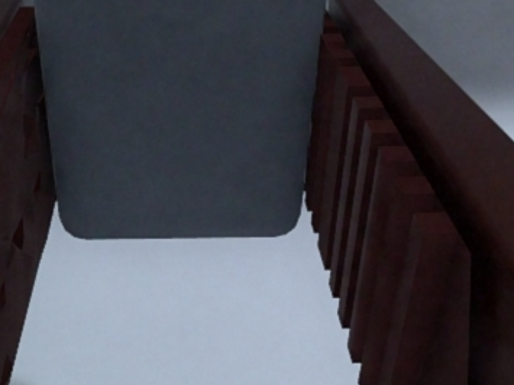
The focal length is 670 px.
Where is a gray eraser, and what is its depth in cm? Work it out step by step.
Pixel: (164, 86)
Edges: (41, 69), (316, 69)
Apparent size = 316 - 41 = 275 px
Real size: about 2.7 cm
Distance = focal length * real size / apparent size = 670 * 2.7 / 275 = 6.6 cm
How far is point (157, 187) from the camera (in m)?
0.074
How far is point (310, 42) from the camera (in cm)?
6.5
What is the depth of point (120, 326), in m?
0.129
